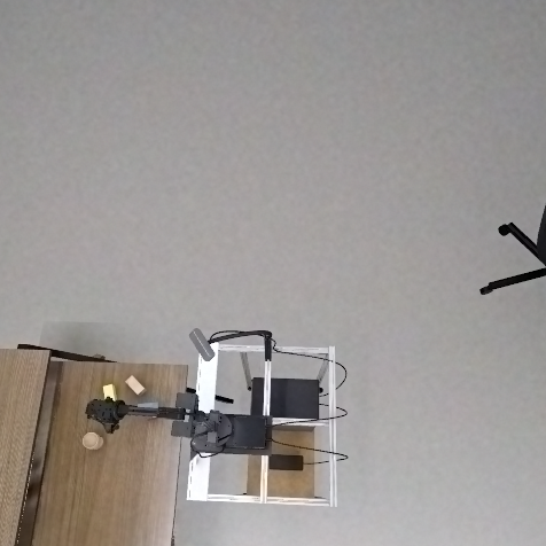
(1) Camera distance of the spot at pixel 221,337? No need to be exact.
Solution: I'd say 1.3 m.
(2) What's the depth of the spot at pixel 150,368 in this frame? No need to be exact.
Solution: Maybe 1.5 m.
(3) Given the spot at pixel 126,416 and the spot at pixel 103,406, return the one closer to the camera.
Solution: The spot at pixel 103,406 is the nearer one.
